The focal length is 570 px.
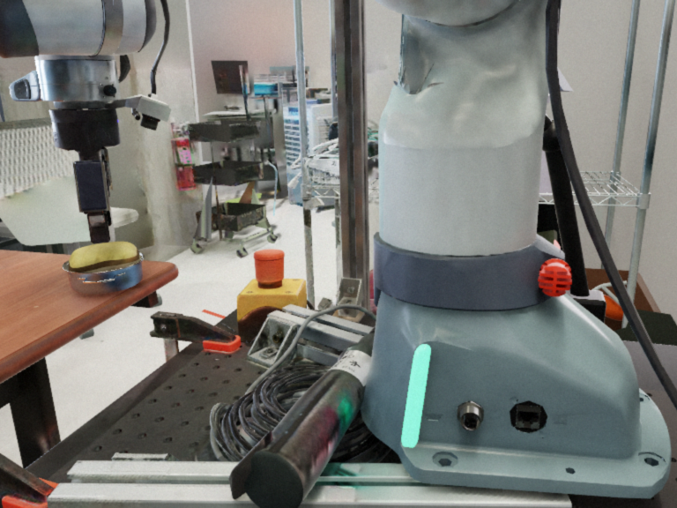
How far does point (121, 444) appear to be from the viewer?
0.496 m

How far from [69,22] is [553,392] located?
0.552 metres

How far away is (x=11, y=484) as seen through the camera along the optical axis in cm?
42.5

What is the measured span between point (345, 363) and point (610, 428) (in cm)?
19.8

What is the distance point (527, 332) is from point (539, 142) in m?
0.121

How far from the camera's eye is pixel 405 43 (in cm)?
38.9

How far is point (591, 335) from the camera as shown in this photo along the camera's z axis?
0.372 m

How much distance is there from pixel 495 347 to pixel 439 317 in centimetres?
4.0

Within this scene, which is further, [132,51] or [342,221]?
[342,221]

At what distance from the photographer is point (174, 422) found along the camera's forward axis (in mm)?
526

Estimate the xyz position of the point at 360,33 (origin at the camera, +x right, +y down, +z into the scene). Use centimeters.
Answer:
(2.7, -25.5, 66.6)

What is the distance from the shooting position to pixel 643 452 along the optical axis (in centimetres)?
36.9

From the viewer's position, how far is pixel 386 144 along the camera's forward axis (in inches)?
14.53

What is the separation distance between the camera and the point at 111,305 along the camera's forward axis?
0.725m

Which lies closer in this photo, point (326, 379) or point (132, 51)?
point (326, 379)

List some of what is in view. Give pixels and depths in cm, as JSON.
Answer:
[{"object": "black cylinder", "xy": [326, 415], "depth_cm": 38.8}, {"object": "grey cable", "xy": [283, 357], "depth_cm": 59.4}, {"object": "silver metal container", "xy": [120, 280], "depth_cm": 74.8}]

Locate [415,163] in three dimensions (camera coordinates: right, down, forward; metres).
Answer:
(0.048, -0.055, 0.350)

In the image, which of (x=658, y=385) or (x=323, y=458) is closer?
(x=323, y=458)
